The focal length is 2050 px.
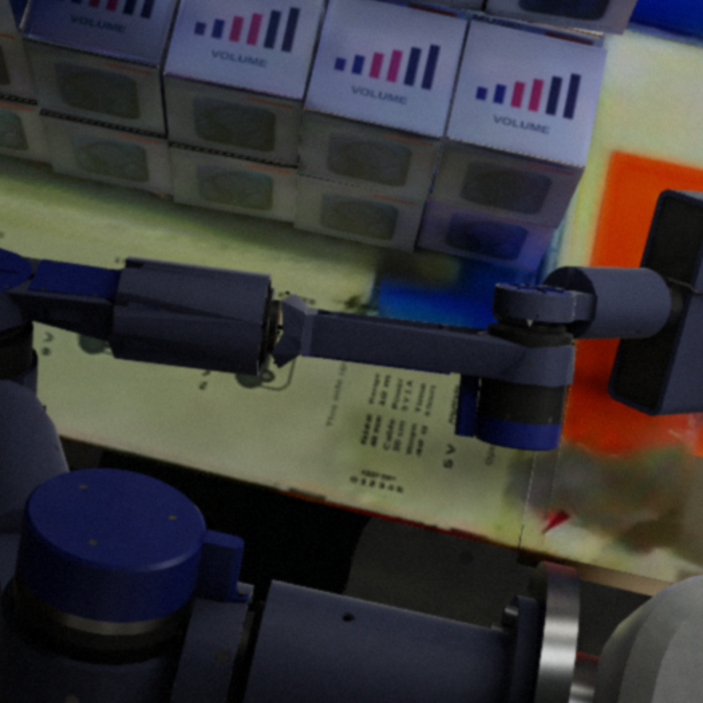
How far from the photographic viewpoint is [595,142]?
163.4 centimetres

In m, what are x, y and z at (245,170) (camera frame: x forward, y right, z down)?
(1.508, -0.078, -0.133)

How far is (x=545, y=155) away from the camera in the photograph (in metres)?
1.366

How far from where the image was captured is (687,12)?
5.476ft

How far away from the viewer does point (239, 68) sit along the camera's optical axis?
4.501 ft

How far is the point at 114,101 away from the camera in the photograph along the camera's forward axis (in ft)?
4.738

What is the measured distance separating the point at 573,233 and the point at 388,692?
29.09 inches

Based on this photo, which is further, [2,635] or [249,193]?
[249,193]

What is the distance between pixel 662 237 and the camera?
1.374m

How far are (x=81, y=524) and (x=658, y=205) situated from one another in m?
0.578

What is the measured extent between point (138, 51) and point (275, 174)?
176 millimetres

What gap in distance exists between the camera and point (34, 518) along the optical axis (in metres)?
0.932

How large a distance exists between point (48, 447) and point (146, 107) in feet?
1.107

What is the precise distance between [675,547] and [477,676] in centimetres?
63.5

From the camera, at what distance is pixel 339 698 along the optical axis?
93.3cm

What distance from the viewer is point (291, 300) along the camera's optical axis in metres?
1.273

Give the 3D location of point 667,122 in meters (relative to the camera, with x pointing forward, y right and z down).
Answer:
(1.642, 0.254, -0.184)

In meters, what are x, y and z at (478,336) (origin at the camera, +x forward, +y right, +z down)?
(1.261, 0.078, -0.009)

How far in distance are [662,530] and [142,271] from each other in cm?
49.8
